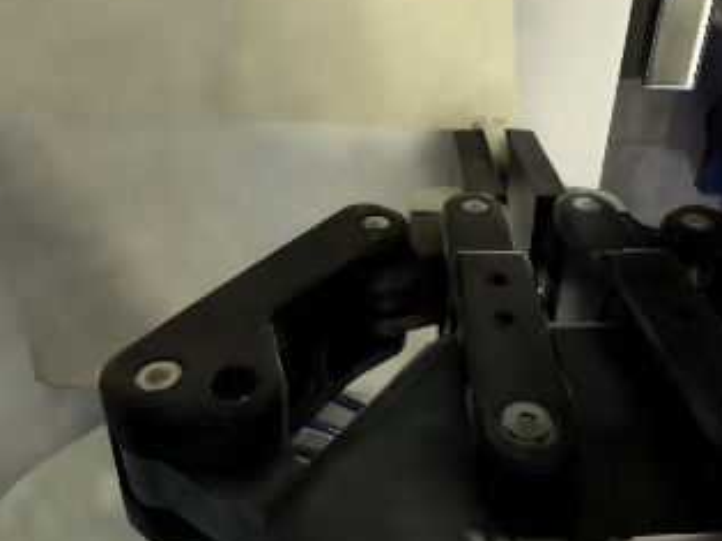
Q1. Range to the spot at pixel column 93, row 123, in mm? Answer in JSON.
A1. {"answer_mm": 181}

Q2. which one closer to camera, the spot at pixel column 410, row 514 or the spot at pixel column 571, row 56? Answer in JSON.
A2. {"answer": "spot at pixel column 410, row 514"}

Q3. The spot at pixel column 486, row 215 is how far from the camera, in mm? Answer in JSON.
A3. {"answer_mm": 122}

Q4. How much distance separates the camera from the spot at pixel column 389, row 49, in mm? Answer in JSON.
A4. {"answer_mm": 168}

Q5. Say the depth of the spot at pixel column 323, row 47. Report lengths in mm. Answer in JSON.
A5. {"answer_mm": 170}

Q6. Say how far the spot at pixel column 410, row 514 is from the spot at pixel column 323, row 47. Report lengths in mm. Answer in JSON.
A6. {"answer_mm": 126}

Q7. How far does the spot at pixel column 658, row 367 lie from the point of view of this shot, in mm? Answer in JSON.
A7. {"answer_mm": 86}

